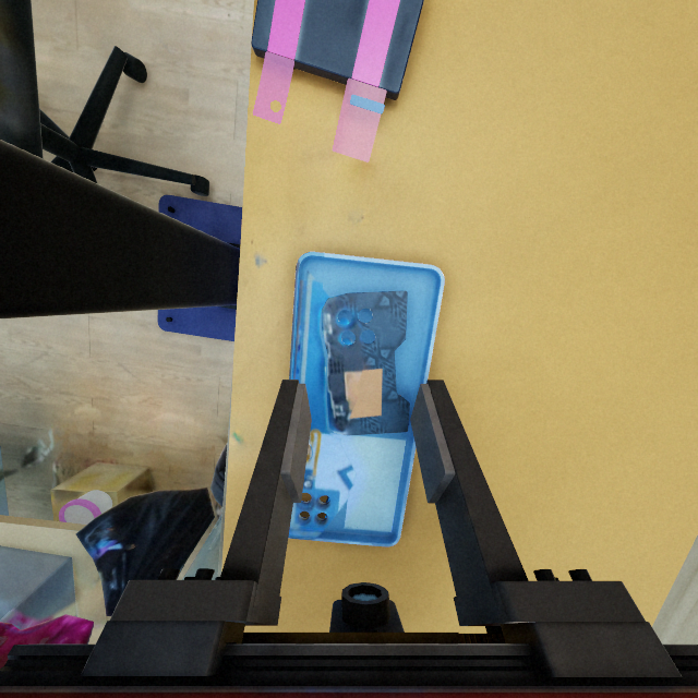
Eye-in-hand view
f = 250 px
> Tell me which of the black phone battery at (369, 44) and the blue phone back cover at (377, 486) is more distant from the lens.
The blue phone back cover sits farther back.
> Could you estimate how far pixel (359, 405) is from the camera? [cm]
Pixel (359, 405) sits about 13.5 centimeters away.
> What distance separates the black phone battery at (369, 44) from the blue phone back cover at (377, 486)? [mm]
About 213 millimeters, straight-line.
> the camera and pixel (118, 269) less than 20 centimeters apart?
No
